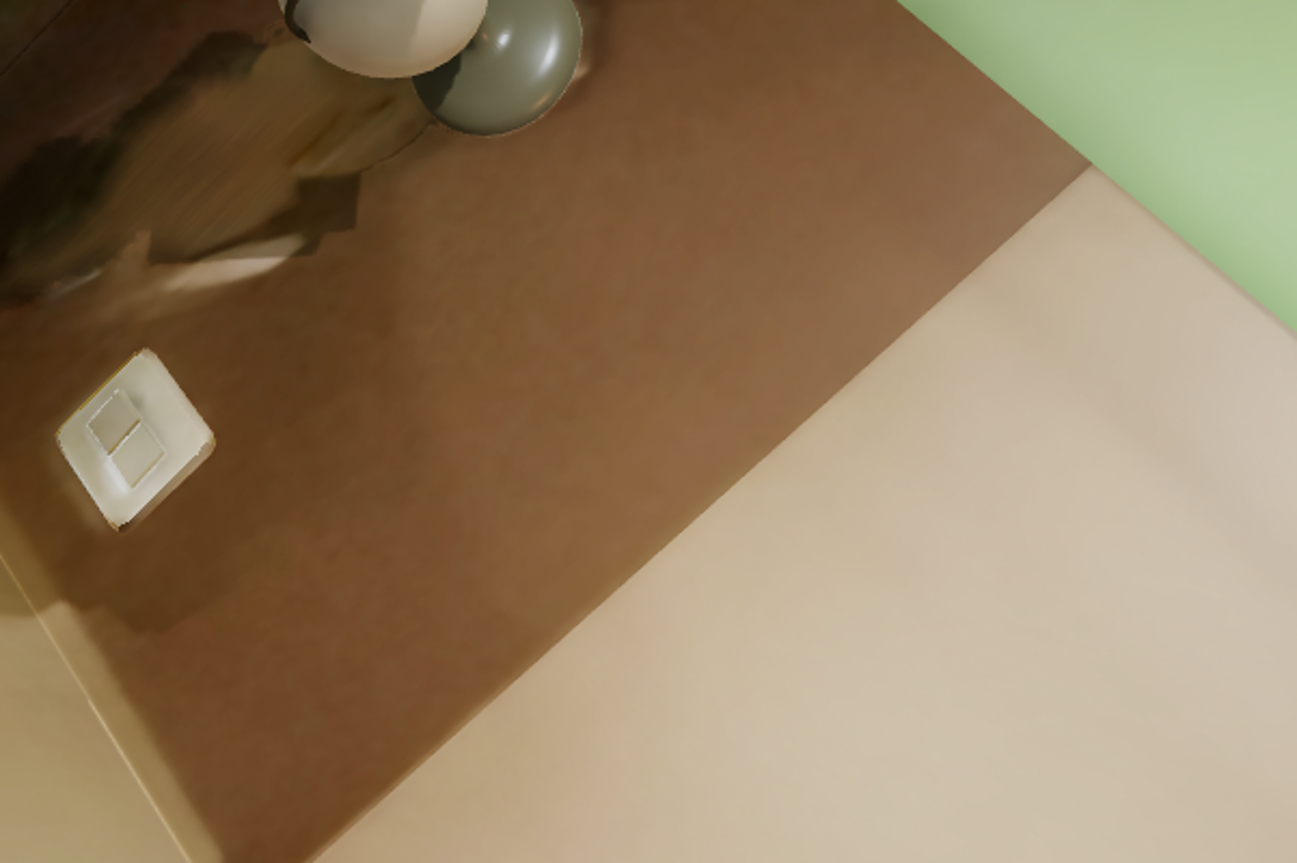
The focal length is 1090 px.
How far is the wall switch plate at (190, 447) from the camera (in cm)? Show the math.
True span ≈ 8.6 cm
Edge pixels: (85, 487), (183, 393)
Apparent span = sqrt((183 - 85)^2 + (487 - 393)^2) = 136 px
Distance = focal length * true span / apparent span = 1090 * 8.6 / 136 = 68.9 cm
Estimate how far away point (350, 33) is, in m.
0.526
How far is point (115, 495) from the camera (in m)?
0.671
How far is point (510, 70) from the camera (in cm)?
62.3
